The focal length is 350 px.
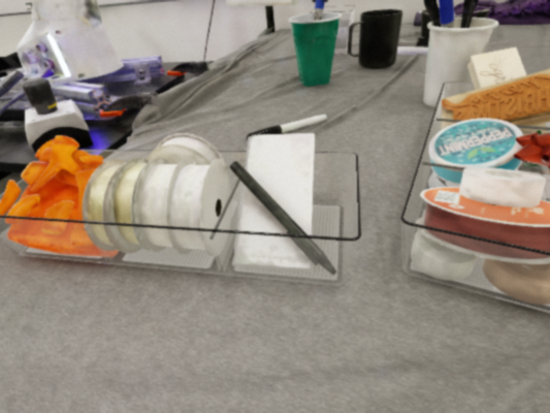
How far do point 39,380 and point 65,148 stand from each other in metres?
0.226

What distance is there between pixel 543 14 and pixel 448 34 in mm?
728

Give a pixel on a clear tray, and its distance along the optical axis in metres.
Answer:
(267, 249), 0.258 metres

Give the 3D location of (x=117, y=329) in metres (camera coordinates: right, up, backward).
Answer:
(-0.119, -0.093, -0.255)

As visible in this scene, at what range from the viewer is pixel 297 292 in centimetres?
27.5

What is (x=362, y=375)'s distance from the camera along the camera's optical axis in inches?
8.54

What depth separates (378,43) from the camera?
0.719m

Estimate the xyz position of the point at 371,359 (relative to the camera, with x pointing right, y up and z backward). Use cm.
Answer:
(6.2, -9.9, -22.8)

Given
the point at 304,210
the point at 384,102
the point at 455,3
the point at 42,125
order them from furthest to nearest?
the point at 455,3 > the point at 384,102 > the point at 42,125 > the point at 304,210

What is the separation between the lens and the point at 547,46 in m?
0.799

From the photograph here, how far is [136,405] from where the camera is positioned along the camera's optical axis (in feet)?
0.682

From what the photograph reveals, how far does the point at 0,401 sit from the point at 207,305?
0.144 m

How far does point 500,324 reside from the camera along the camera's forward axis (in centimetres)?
24.6

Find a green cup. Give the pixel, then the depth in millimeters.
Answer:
(314, 68), 672 millimeters

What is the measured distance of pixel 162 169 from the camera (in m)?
0.286

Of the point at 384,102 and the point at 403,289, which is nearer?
the point at 403,289

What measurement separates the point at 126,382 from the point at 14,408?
6.9 centimetres

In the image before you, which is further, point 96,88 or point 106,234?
point 96,88

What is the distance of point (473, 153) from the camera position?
332 mm
